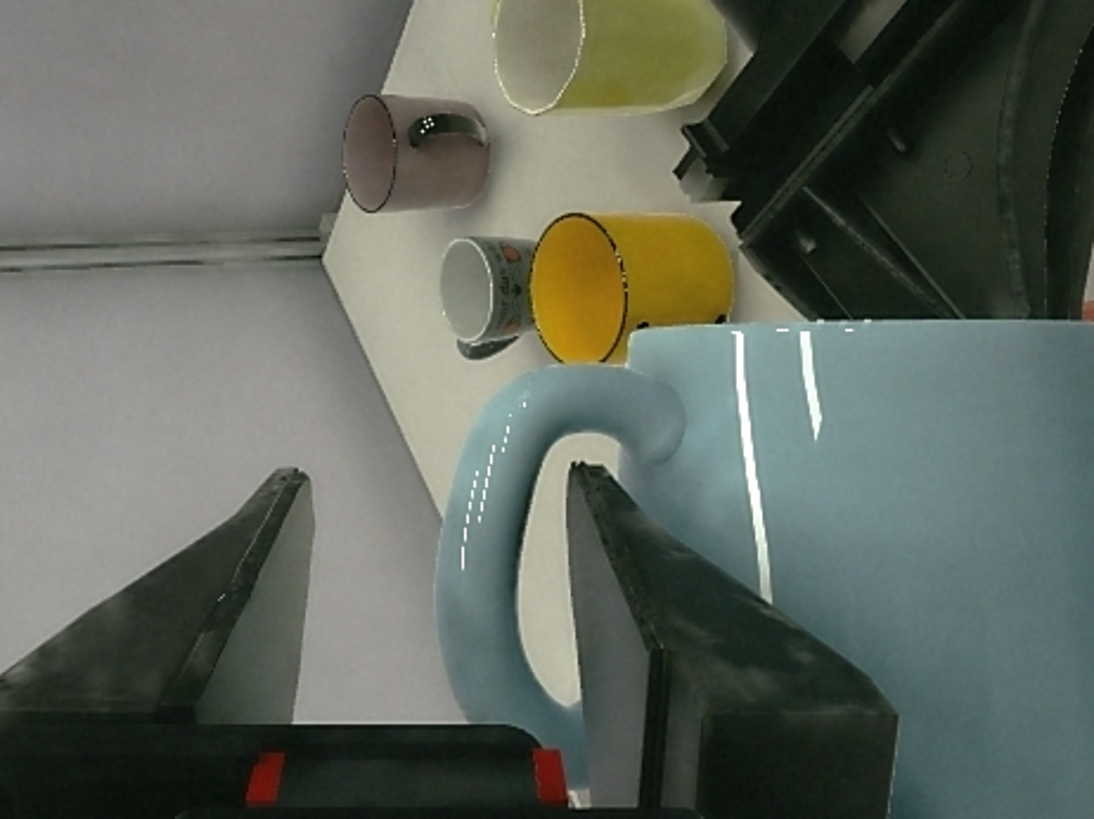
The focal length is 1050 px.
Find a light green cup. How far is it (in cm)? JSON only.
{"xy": [588, 13], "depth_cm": 52.2}
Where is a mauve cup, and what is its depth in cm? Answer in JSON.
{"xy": [396, 169], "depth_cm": 75.7}
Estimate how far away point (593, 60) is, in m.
0.530
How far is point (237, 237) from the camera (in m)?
1.091
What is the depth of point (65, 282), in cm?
100.9
